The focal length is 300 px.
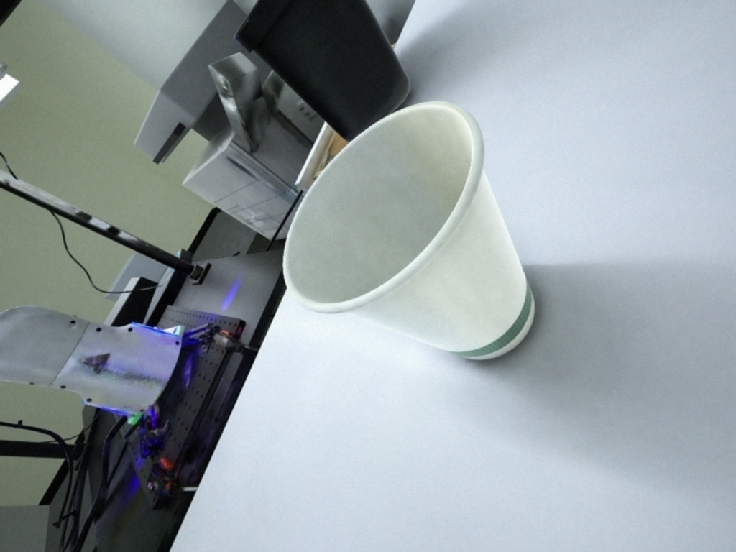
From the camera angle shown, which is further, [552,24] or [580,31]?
[552,24]

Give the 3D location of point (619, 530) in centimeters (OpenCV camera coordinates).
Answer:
(8.8, 8.9, 10.5)

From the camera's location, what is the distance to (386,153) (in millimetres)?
136

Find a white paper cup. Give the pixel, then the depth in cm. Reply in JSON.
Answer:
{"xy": [430, 208], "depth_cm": 15.8}

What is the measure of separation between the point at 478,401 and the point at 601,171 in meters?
0.144

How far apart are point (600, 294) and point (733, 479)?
0.072 metres

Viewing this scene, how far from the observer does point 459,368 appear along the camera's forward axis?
16.8cm

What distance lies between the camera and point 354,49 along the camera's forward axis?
1.003 ft

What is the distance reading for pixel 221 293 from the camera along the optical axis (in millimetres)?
702

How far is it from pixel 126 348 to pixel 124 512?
0.292m

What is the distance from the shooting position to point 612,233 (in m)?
0.149

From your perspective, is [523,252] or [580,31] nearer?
[523,252]

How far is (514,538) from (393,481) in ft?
0.204

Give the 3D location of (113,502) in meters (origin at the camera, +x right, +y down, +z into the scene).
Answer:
(-0.484, 0.432, 0.568)

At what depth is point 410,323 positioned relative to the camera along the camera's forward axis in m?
0.105

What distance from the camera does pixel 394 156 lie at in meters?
0.137

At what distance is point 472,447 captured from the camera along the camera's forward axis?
146 mm

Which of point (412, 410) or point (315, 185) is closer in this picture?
point (315, 185)
